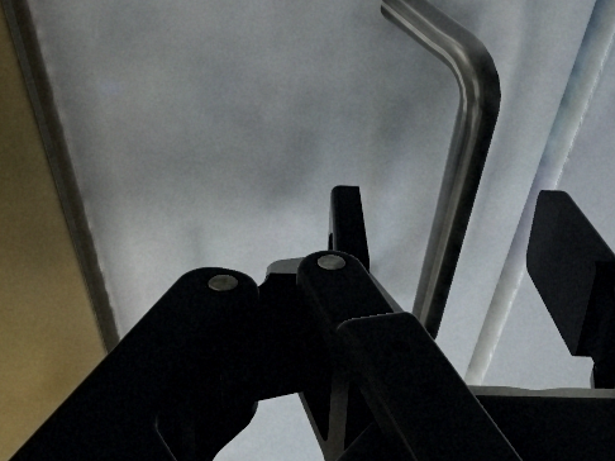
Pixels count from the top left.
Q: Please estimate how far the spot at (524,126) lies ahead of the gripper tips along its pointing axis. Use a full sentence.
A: The approach depth from the fingertips to the spot at (524,126) is about 6.1 centimetres.
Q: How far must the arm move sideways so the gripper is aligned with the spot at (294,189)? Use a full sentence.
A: Measured sideways from the fingers, the position of the spot at (294,189) is 3.6 centimetres left.
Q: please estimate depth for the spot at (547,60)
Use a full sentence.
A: The distance between the lens and the spot at (547,60) is 21.1 centimetres.
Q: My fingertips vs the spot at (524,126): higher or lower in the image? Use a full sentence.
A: The fingertips are lower in the image.
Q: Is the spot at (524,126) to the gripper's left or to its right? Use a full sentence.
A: In the photo, the spot at (524,126) is found to the right of the gripper.
